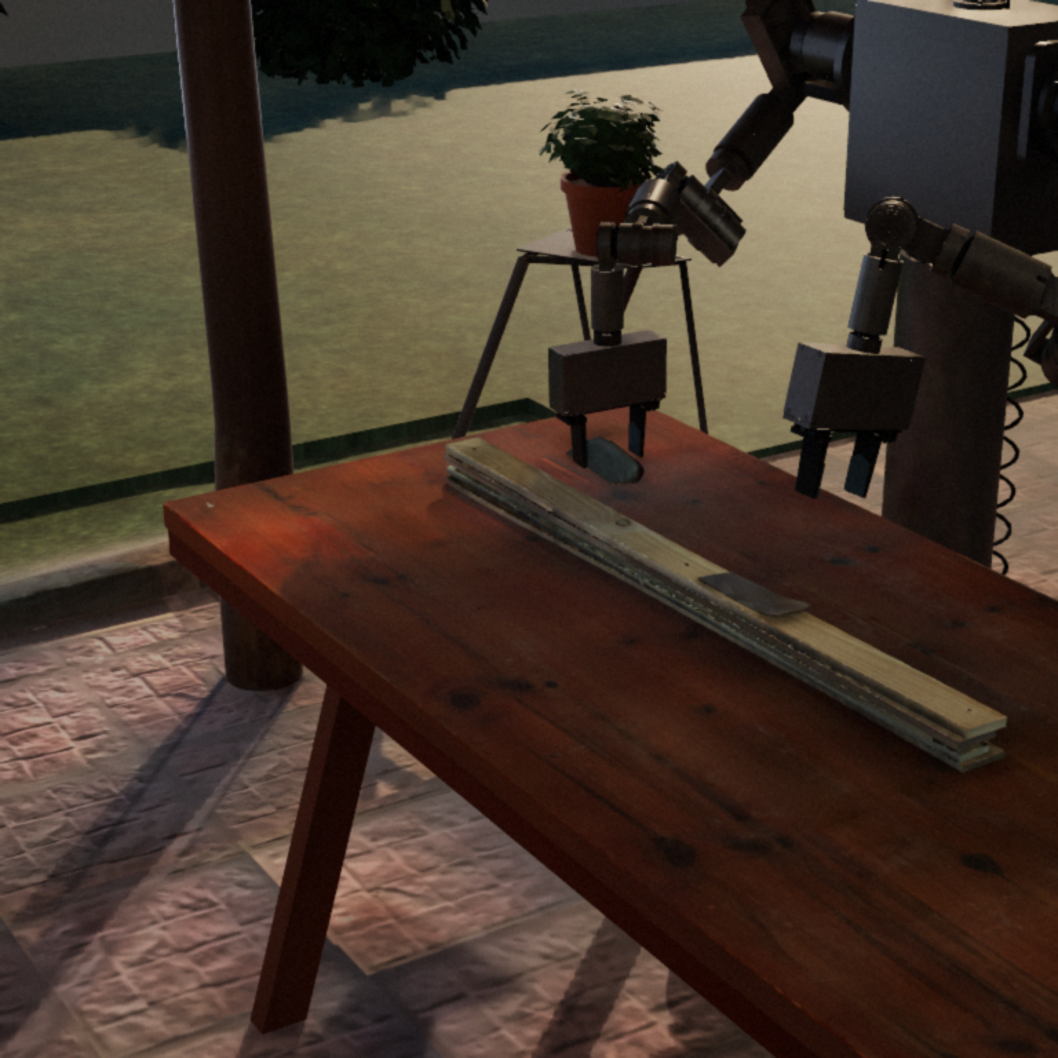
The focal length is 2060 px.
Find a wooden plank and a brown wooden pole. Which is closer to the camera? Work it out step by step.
Wooden plank: pixel (464, 489), depth: about 265.1 cm
Brown wooden pole: pixel (211, 120), depth: about 339.2 cm
Comparison: 265.1 < 339.2
Closer to the camera: wooden plank
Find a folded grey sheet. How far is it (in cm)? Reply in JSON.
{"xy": [599, 448], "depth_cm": 276.1}
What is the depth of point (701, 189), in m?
2.81
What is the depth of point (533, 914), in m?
3.12
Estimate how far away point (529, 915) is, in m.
3.12
